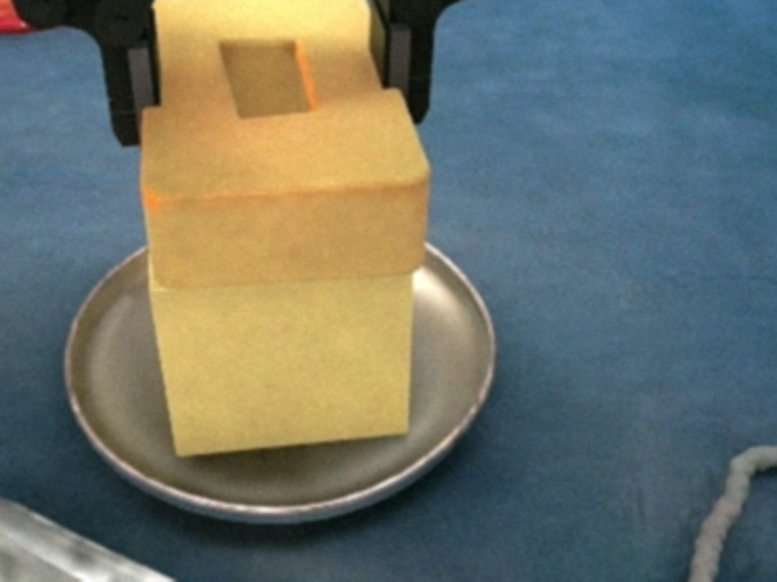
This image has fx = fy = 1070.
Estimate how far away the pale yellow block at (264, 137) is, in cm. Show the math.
True span ≈ 6.6 cm
Opposite edges: (142, 145), (414, 128)
Span in the image = √((414 − 142)² + (145 − 128)²) = 273 px
Distance from the camera = focal length × true span ÷ span in the image = 1070 × 6.6 ÷ 273 = 25.9 cm
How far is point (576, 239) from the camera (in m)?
0.397
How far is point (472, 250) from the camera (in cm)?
39.5
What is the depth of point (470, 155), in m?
0.443
